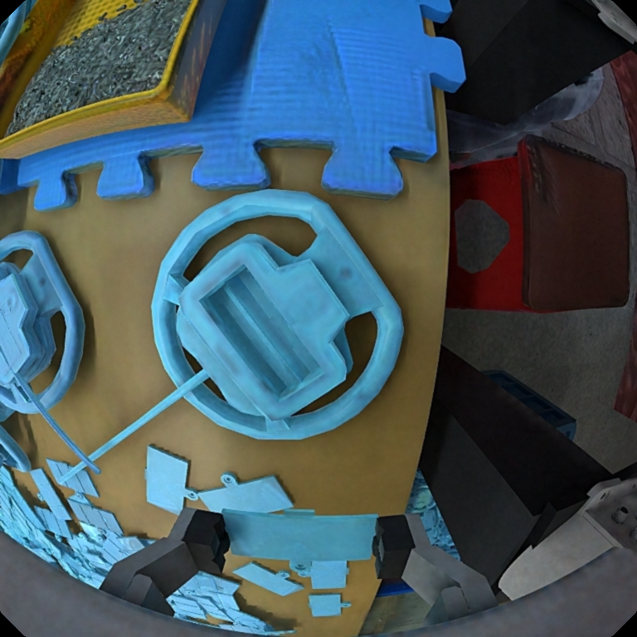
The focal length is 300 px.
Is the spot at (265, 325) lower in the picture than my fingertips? No
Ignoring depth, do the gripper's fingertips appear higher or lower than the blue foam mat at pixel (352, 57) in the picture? Lower
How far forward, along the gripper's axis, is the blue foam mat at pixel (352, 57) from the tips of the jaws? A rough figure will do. Approximately 4 centimetres
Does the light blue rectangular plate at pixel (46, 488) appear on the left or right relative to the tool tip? Left
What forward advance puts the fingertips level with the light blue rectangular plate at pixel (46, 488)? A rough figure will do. Approximately 5 centimetres
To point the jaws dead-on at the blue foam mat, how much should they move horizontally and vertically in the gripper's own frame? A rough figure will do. Right by 2 centimetres; up by 18 centimetres
